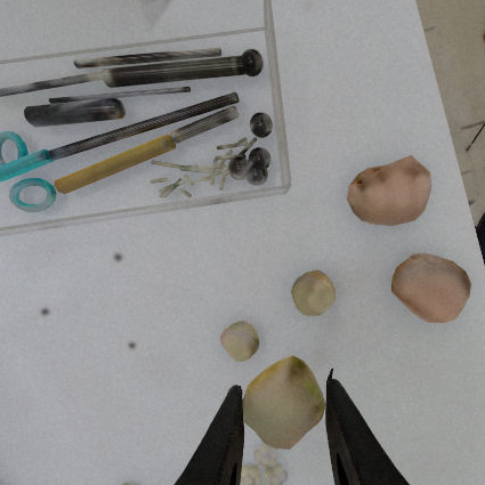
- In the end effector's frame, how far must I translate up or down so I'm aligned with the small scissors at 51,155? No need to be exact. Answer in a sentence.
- Move 3 inches up.
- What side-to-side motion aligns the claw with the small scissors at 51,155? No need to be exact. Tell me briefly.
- 5 inches to the left, roughly.
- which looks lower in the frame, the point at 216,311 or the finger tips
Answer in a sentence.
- In the frame, the finger tips appear lower than the point at 216,311.
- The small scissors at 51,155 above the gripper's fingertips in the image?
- Yep.
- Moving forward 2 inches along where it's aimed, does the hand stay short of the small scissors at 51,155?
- Yep.
